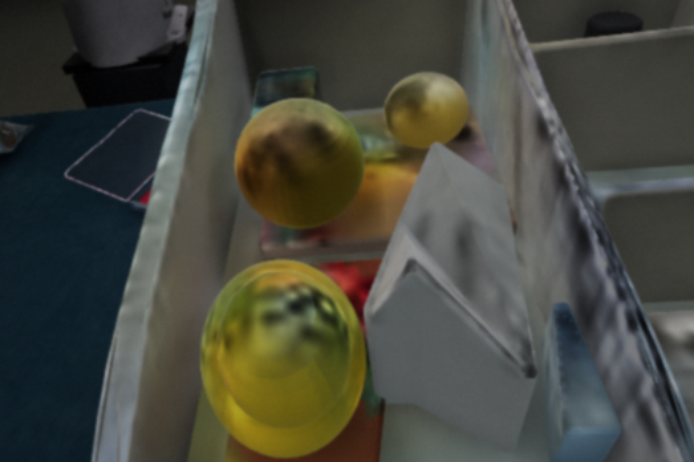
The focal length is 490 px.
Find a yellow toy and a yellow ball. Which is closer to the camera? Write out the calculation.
Yellow toy: at (260, 385), depth: about 6.7 cm
Yellow ball: at (274, 161), depth: about 11.4 cm
Depths: 6.7 < 11.4
Closer: yellow toy
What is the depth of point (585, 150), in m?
0.138
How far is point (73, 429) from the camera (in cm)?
30.4
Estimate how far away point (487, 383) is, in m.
0.080
